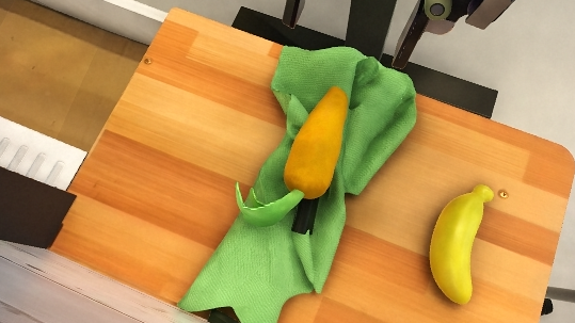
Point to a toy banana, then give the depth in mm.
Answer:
[462, 216], 353 mm

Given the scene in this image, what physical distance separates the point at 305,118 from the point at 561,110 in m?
0.884

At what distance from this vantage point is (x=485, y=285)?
36.7 centimetres

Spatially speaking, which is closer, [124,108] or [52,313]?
[52,313]

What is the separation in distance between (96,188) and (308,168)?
188 mm

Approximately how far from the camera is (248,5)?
1.129m

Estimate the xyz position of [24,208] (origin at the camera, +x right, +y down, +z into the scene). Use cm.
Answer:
(-18.8, 3.4, 34.3)

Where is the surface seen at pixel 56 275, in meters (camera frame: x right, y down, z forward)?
(-0.138, 0.068, 0.287)

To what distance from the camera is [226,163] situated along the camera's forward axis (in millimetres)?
407

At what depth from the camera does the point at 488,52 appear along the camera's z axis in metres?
1.070

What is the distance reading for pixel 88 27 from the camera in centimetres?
54.8

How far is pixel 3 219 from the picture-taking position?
32.7 cm

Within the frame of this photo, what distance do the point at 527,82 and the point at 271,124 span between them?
33.56 inches

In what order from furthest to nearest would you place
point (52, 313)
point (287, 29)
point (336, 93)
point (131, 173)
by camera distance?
point (287, 29), point (131, 173), point (336, 93), point (52, 313)

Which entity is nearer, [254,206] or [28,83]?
[254,206]

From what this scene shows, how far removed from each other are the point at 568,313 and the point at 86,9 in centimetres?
96.7

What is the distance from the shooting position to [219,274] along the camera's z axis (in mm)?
353

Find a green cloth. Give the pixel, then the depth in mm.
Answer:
(384, 116), 402 mm

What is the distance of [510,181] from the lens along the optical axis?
0.393m

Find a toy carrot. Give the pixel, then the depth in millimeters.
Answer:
(319, 157), 348 millimeters
